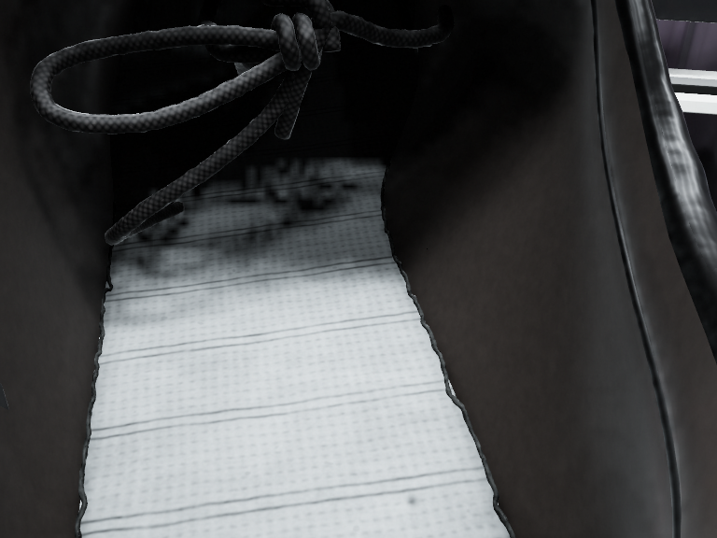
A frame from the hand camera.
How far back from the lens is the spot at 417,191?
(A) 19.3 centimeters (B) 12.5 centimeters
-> (B) 12.5 centimeters
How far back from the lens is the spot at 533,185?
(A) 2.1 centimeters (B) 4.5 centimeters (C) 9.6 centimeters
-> (C) 9.6 centimeters
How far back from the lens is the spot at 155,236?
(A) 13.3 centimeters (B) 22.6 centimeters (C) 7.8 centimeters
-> (A) 13.3 centimeters
